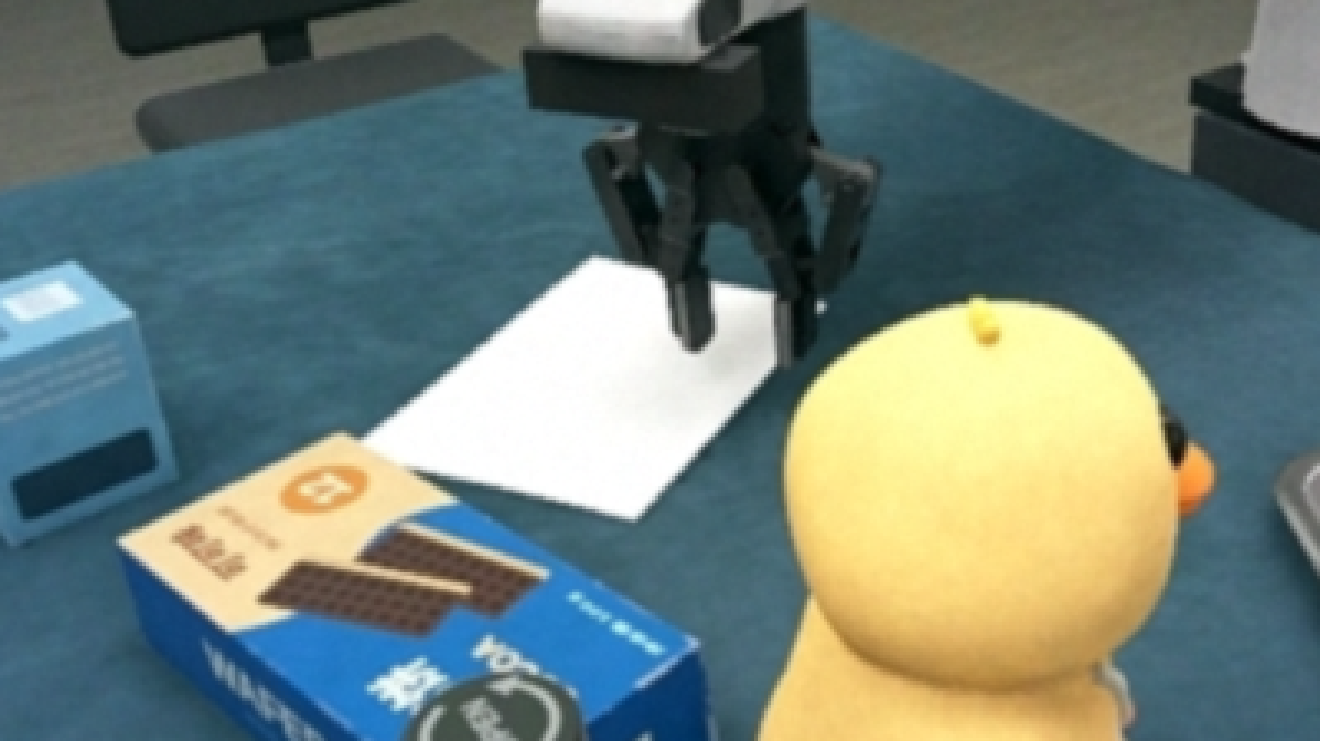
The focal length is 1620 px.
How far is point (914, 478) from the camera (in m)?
0.372
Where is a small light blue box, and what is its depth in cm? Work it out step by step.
Location: (81, 435)
Edges: (4, 281), (85, 515)
Apparent size = √((85 − 4)² + (515 − 281)²) = 248 px
Actual size ≈ 10.8 cm
Depth = focal length × actual size / apparent size = 1620 × 10.8 / 248 = 70.5 cm
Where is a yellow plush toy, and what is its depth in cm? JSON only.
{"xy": [888, 716], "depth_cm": 39.5}
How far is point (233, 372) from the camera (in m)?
0.797
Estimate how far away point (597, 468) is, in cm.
70.2
